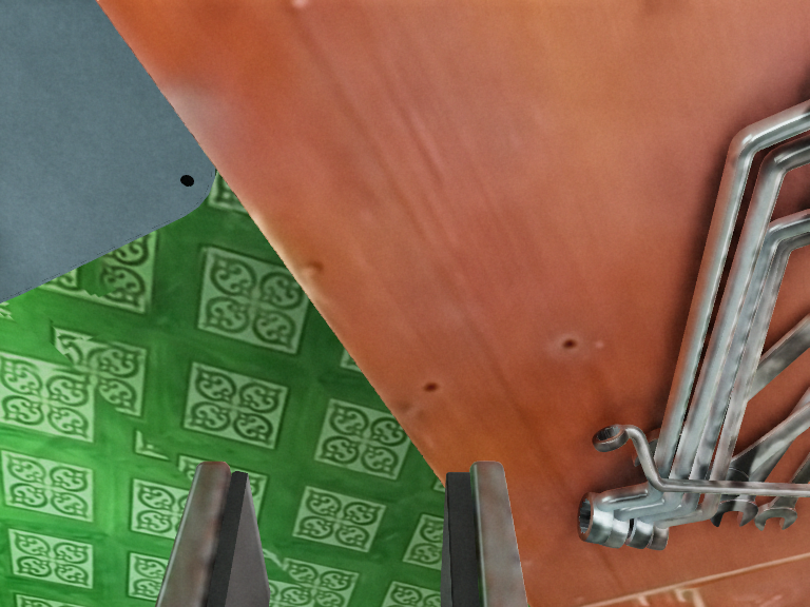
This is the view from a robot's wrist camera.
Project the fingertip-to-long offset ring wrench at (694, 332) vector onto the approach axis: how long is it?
About 7.0 inches.
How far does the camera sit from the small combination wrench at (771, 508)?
About 16.8 inches.
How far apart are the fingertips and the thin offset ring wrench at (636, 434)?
About 11.1 inches.
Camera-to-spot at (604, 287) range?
About 13.4 inches.
